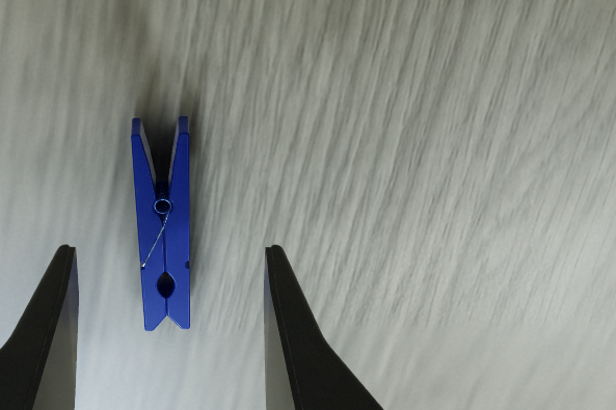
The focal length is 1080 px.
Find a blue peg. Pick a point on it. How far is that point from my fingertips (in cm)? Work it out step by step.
Where the fingertips would meet: pixel (171, 272), depth ≈ 19.3 cm
Blue peg: pixel (161, 251), depth ≈ 21.0 cm
Ahead = object depth − fingertip depth = 21.0 − 19.3 = 1.7 cm
Right of the fingertips ≈ -0.2 cm
Down from the fingertips ≈ -0.2 cm
Total distance = √(ahead² + right² + down²) = √(1.7² + (-0.2)² + (-0.2)²) = 1.7 cm
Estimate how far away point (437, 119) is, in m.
0.209
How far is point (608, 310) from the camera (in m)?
0.231
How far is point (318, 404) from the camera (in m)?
0.152
